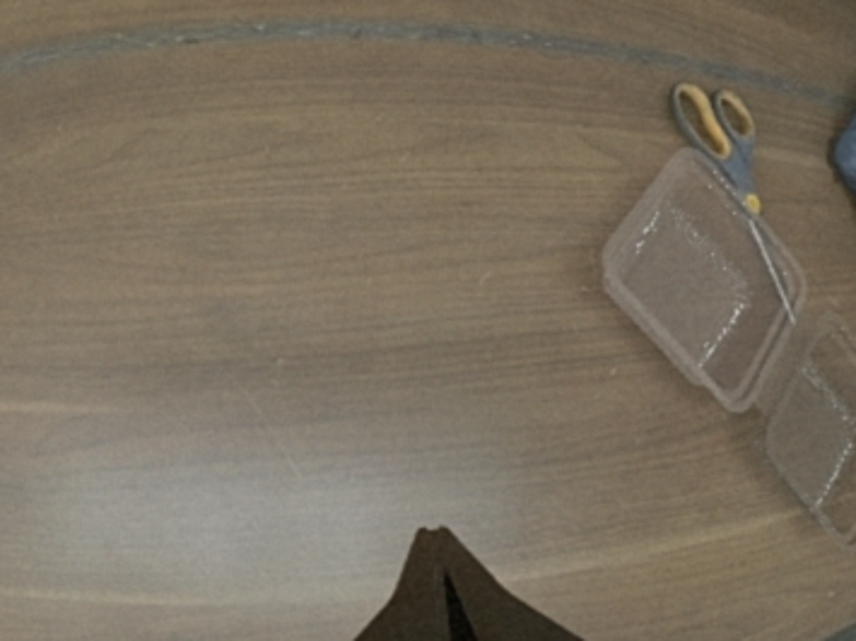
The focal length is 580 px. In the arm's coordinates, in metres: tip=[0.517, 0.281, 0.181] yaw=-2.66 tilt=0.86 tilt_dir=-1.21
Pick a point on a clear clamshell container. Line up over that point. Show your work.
Clear clamshell container: pixel (686, 283)
Going straight down, the gripper lands at: (355, 484)
Offset right in the picture ~ 0.216 m
Offset up in the picture ~ 0.122 m
Picture right, in the arm's axes = (cos(yaw), sin(yaw)) = (cos(-2.66), sin(-2.66)) = (-0.886, -0.463)
Picture up, in the arm's axes = (-sin(yaw), cos(yaw)) = (0.463, -0.886)
Move = offset right * picture right + offset up * picture up = 0.216 * (-0.886, -0.463) + 0.122 * (0.463, -0.886) = (-0.135, -0.208) m
New position = tip + move = (0.517, 0.281) + (-0.135, -0.208) = (0.382, 0.073) m
Length of the move = sqrt((-0.135)**2 + (-0.208)**2) = 0.248 m
Lined up to begin with (within 0.02 m)? 0.248 >= 0.02, so no
